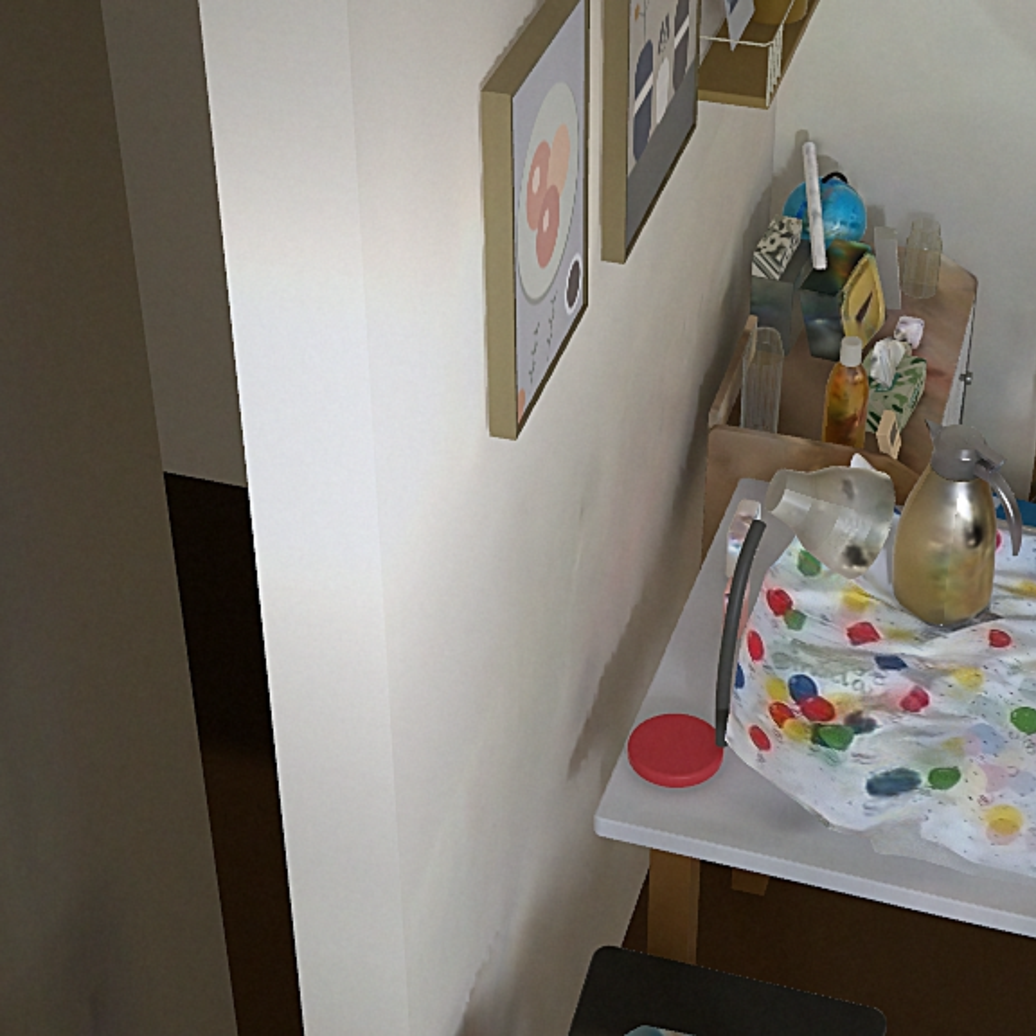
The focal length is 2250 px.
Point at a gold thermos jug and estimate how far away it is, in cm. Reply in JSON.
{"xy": [964, 547], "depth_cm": 302.5}
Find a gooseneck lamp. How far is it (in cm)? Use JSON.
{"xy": [831, 511], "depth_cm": 271.6}
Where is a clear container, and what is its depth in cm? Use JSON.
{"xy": [767, 373], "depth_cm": 331.6}
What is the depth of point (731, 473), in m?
3.392
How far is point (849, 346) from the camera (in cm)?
328.5
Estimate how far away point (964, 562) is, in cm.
303.7
